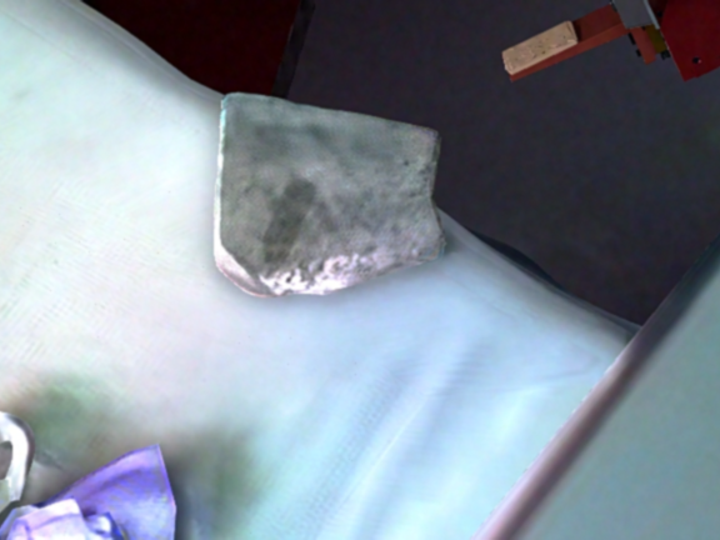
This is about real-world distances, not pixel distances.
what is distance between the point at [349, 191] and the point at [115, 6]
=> 0.75 meters
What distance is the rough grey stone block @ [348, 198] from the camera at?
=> 1.69 meters
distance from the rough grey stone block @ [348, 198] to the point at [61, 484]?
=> 0.22 meters
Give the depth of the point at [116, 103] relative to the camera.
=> 1.75 meters
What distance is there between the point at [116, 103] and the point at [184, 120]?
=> 0.04 meters
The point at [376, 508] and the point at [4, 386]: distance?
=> 0.21 meters
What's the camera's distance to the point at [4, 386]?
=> 1.67 meters
